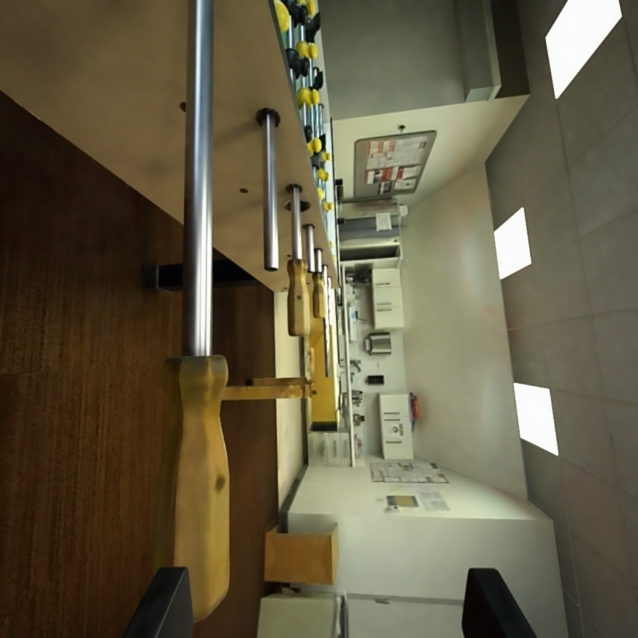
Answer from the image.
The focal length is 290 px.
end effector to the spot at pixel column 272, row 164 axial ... 29.0 cm
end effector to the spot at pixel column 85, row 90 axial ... 27.4 cm
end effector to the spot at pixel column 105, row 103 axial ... 28.9 cm
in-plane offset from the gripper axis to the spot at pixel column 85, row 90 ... left 24.4 cm and up 25.3 cm
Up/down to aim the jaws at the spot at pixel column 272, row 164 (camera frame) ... up
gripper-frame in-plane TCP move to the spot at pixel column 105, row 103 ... left 23.4 cm and up 24.8 cm
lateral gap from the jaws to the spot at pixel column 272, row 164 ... left 5.5 cm
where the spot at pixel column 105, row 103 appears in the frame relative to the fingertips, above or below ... above
